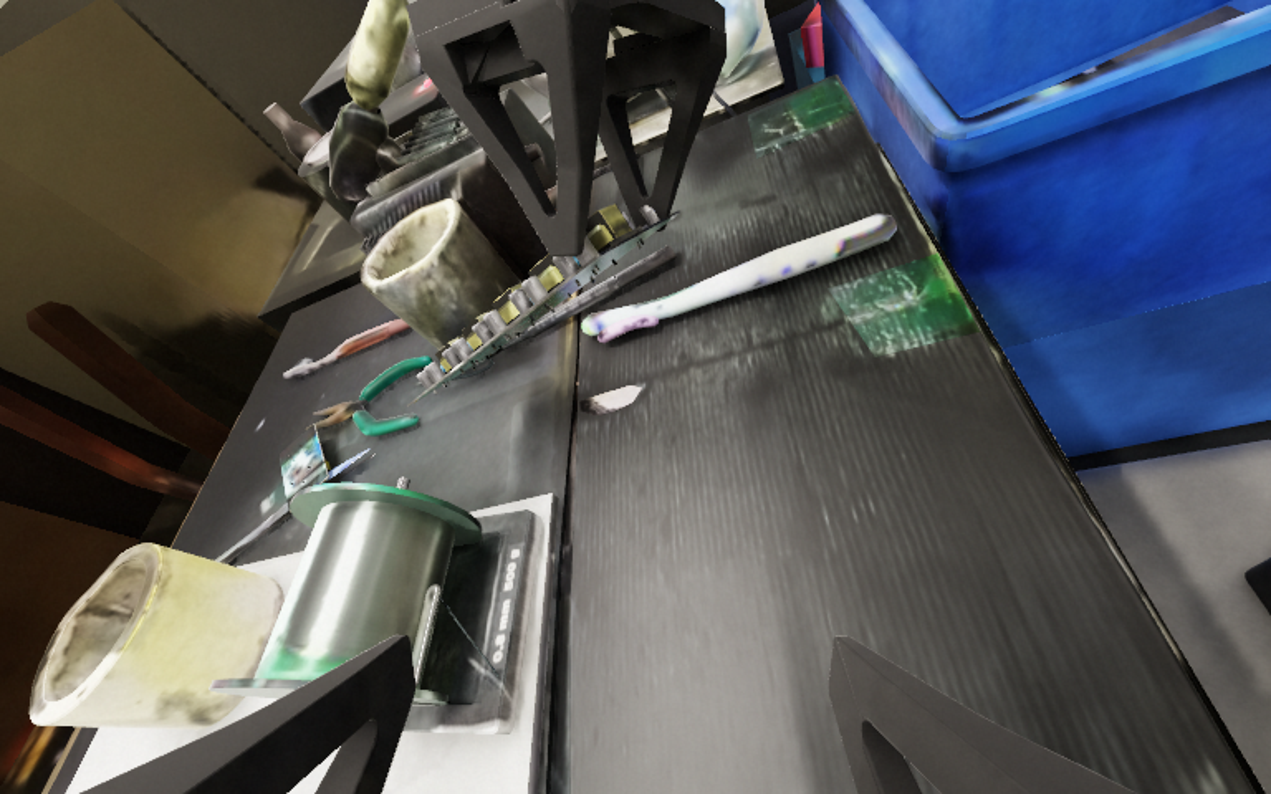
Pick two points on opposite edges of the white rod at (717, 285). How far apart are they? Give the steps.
Actual size: about 20.5 cm
Edges: (586, 332), (896, 223)
Size in pixels = sqrt((896 - 586)^2 + (332 - 223)^2) = 329 px
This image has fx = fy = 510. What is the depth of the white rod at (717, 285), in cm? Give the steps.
Depth = focal length * actual size / size in pixels = 510 * 20.5 / 329 = 31.8 cm
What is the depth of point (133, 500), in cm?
89.8
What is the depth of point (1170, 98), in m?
0.372
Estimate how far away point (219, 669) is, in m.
0.296
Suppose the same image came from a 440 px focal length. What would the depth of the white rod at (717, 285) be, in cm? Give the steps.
Depth = focal length * actual size / size in pixels = 440 * 20.5 / 329 = 27.4 cm
